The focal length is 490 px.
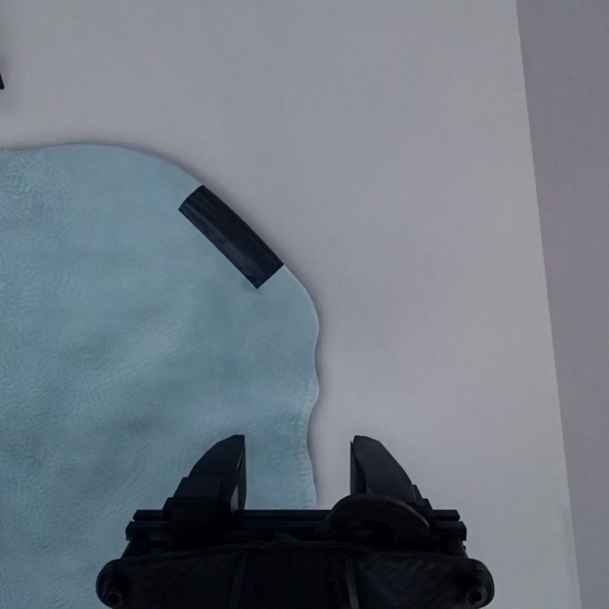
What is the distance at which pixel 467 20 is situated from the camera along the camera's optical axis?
7.68 inches

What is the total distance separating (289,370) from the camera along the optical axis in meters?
0.21

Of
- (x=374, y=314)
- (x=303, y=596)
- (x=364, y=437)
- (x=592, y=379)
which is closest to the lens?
(x=303, y=596)

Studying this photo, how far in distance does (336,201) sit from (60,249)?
0.12 meters

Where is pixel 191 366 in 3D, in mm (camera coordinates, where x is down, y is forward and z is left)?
(27, 213, 50)

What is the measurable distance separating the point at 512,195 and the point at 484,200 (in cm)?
1.2

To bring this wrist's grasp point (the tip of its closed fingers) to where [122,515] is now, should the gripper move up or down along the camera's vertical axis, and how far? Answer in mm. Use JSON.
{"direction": "down", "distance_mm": 35}

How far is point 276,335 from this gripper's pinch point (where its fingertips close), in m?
0.05

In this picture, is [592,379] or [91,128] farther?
[592,379]

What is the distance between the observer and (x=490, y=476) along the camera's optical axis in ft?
0.74

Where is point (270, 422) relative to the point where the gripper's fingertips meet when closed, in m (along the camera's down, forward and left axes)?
(-0.010, 0.026, 0.013)

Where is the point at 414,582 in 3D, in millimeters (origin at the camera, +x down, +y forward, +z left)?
(71, 125, -28)

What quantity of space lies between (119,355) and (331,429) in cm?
9.9

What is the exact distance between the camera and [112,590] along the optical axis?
4.78 inches

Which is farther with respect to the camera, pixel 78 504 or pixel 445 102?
pixel 78 504

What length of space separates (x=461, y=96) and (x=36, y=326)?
0.20m

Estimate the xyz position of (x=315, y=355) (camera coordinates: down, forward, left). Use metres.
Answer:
(0.023, 0.216, -0.005)

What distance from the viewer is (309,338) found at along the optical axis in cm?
20.8

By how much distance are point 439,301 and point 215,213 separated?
0.337 ft

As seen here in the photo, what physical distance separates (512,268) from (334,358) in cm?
8.7

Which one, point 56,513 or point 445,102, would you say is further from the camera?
point 56,513

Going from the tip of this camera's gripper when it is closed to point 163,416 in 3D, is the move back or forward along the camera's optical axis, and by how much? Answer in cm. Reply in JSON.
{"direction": "forward", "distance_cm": 2.4}

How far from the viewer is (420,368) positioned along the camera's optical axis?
0.712 feet

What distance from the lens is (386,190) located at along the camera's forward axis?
205 millimetres

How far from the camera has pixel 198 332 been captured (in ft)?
0.69

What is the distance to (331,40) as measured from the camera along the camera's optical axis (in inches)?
7.72

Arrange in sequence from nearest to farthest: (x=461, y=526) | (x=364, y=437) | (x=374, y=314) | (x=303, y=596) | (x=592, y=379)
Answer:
(x=303, y=596) → (x=461, y=526) → (x=364, y=437) → (x=374, y=314) → (x=592, y=379)
